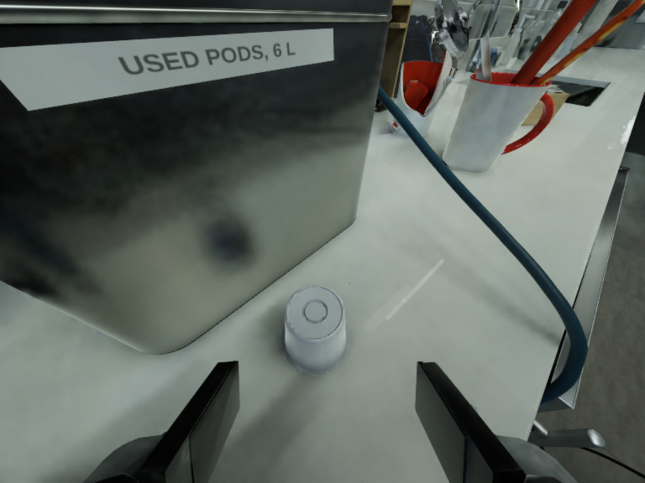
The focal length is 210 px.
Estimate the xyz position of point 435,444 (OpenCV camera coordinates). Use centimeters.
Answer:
(3.6, 6.5, 6.8)

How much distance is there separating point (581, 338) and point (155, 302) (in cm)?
27.6

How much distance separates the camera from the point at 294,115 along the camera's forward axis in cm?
11.5

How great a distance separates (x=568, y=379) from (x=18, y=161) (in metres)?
0.317

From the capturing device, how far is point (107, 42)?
0.060m

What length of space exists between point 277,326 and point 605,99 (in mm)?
1147

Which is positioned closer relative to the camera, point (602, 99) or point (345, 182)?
point (345, 182)

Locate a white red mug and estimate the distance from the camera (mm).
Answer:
(479, 137), 296 mm

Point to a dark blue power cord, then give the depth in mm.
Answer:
(576, 330), 150 mm

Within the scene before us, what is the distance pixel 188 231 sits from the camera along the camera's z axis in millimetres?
107

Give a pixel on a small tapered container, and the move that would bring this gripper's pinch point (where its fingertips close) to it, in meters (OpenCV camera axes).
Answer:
(311,319), offset (-0.008, -0.009, 0.036)

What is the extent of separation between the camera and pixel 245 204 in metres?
0.123

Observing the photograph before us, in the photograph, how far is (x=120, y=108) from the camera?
0.226 ft

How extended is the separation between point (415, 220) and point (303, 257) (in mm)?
143

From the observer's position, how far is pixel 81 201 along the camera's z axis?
7.4 centimetres

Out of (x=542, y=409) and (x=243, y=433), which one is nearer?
(x=243, y=433)

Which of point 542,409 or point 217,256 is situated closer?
point 217,256

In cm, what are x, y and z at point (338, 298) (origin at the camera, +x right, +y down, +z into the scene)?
(1.0, 3.6, 13.5)

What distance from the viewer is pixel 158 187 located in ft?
0.288

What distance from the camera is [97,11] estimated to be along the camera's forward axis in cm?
5.6
